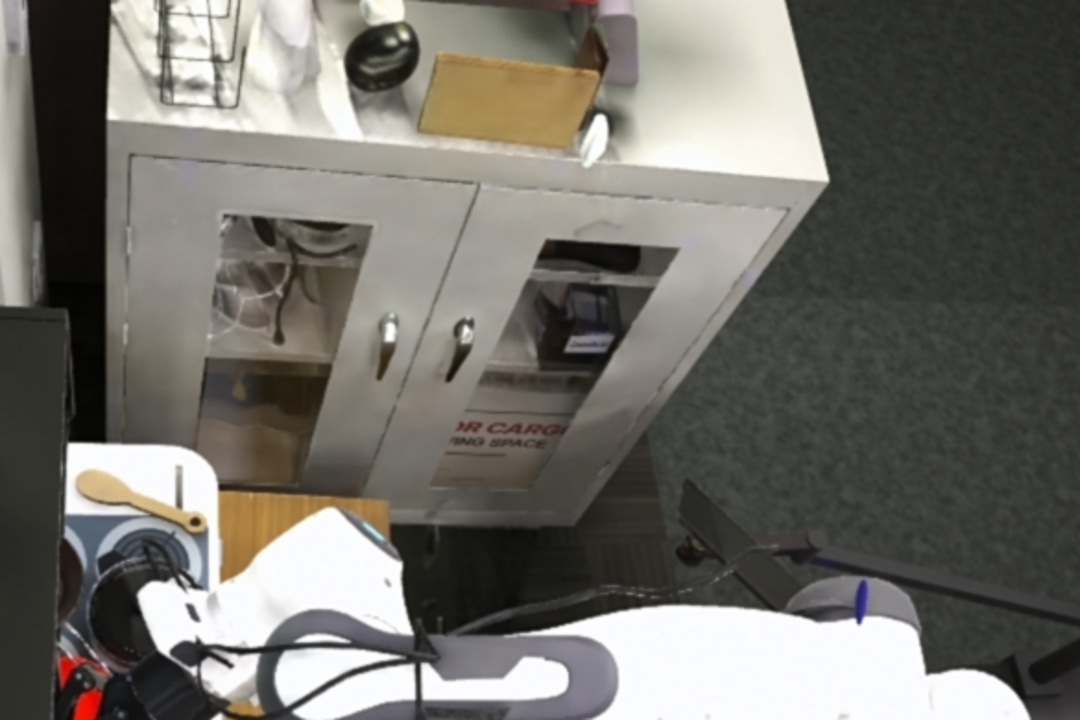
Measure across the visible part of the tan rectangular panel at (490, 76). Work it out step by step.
True span ≈ 19.8 cm
Opposite edges: (432, 70), (598, 89)
Apparent span = √((598 - 432)² + (89 - 70)²) = 167 px
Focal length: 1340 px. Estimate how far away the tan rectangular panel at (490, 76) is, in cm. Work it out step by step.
Depth = focal length × true span / apparent span = 1340 × 19.8 / 167 = 158.9 cm
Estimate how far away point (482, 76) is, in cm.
153.5
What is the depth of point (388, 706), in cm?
94.8
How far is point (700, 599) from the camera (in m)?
2.669
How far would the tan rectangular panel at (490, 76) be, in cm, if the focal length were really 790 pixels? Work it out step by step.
Depth = focal length × true span / apparent span = 790 × 19.8 / 167 = 93.7 cm
